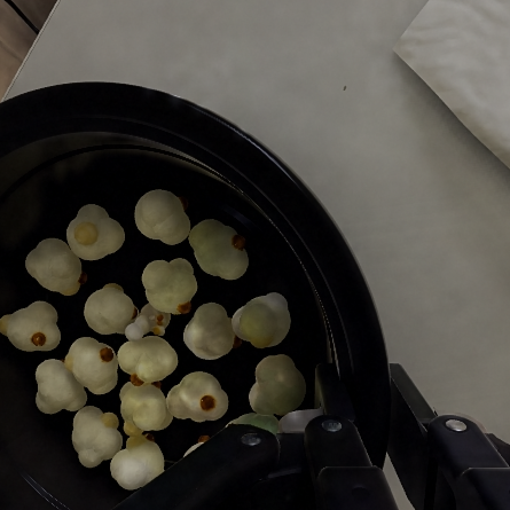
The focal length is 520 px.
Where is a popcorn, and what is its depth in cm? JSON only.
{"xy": [94, 244], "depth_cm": 19.5}
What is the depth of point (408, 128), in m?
0.197
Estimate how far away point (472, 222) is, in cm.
19.8
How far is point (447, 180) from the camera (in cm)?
19.7
